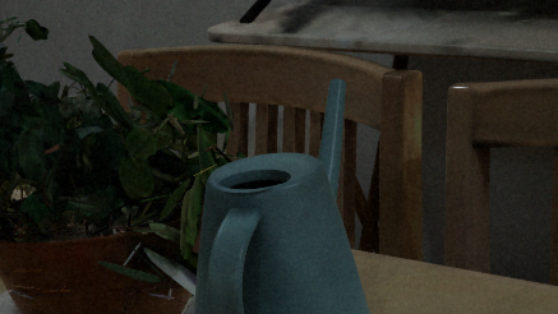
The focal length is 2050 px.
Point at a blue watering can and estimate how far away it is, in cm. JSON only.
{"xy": [276, 227], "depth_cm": 144.7}
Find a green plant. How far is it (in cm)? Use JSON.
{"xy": [139, 266], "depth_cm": 164.6}
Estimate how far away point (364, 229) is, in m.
3.374
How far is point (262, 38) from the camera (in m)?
3.122
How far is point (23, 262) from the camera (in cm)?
164.9
